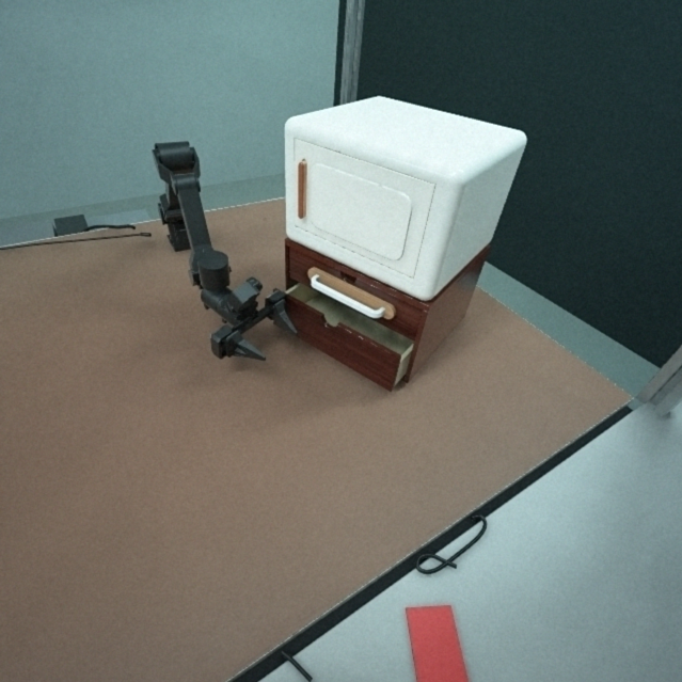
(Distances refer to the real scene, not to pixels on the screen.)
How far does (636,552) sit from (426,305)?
1.697 feet

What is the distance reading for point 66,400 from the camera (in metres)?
0.755

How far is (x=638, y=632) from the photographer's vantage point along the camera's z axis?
1.834 ft

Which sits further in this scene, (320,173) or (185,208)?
(185,208)

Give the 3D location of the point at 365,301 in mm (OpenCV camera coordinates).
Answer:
(48, -78, 790)

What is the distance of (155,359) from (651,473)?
3.279 ft

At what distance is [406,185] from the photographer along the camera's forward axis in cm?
61.2

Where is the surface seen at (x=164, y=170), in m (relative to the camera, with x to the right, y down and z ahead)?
(-0.352, -0.341, 0.804)

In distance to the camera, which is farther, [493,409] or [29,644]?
[493,409]

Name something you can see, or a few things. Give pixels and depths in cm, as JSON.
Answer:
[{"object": "flat red rectangle", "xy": [438, 624], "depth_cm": 54.4}, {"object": "white box", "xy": [393, 223], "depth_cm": 65.7}]

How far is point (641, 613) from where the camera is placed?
57.7cm

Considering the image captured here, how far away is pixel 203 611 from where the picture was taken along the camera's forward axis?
528 millimetres

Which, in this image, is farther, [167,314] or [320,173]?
[167,314]

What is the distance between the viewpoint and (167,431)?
72.2 centimetres

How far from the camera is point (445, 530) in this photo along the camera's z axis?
0.642m

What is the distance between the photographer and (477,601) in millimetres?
572

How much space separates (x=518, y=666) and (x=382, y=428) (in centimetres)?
38.3

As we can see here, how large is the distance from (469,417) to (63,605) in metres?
0.699
